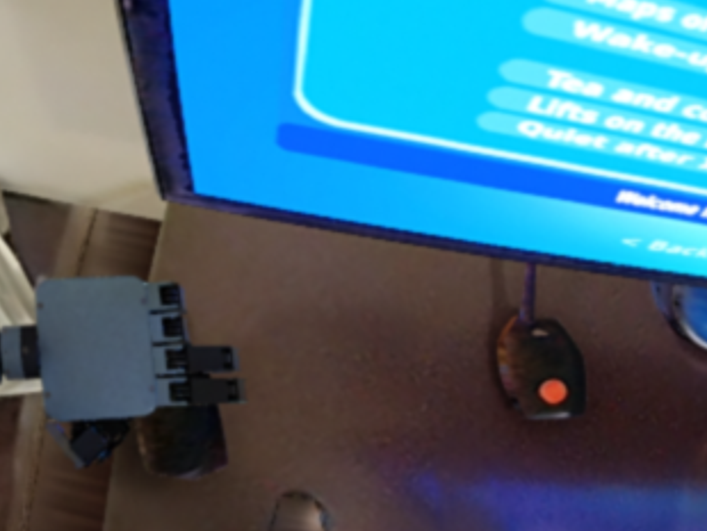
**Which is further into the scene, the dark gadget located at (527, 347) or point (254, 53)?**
dark gadget located at (527, 347)

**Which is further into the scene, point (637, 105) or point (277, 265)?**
point (277, 265)

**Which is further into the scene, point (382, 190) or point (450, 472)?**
point (450, 472)

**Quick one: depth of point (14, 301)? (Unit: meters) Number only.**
0.860

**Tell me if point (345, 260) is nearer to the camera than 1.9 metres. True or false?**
True

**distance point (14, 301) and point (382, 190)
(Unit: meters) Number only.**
0.533

